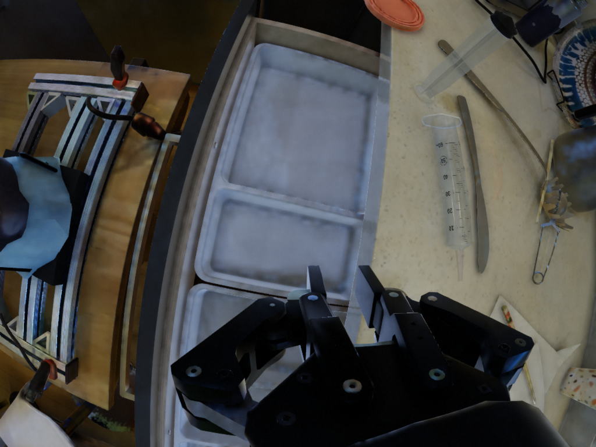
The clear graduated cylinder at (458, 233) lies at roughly 24 cm from the camera.
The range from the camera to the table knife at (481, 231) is 28 cm.
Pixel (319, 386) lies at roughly 7 cm from the camera.
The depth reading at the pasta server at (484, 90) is 30 cm.
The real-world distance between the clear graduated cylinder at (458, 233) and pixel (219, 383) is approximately 25 cm.
